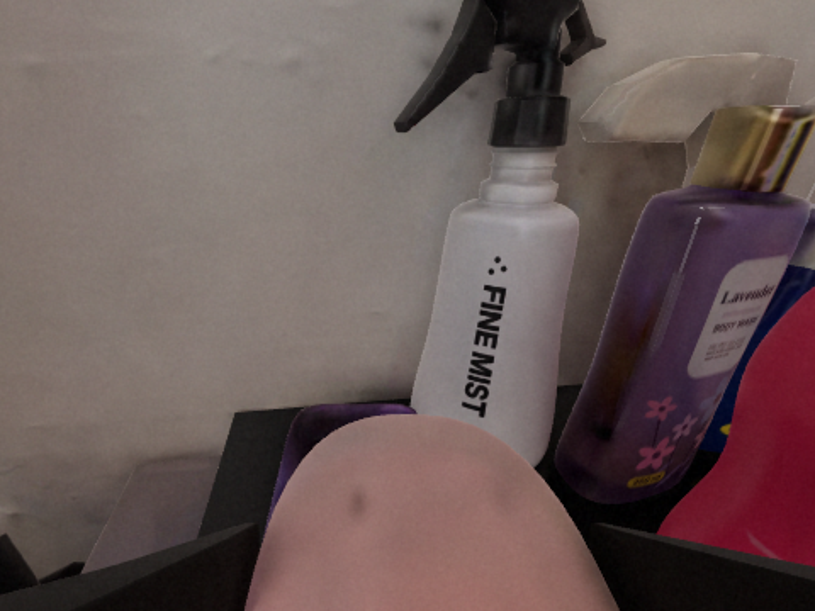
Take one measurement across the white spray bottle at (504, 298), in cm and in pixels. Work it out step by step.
True span: about 6.1 cm
Opposite edges: (436, 285), (563, 310)
Apparent span = sqrt((563 - 436)^2 + (310 - 285)^2) = 129 px
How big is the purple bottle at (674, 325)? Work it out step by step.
True span: about 15.4 cm
Opposite edges: (594, 500), (737, 190)
Apparent span = sqrt((737 - 594)^2 + (500 - 190)^2) = 341 px
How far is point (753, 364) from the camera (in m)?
0.093
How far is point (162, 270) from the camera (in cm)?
19.9
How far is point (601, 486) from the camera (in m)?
0.180
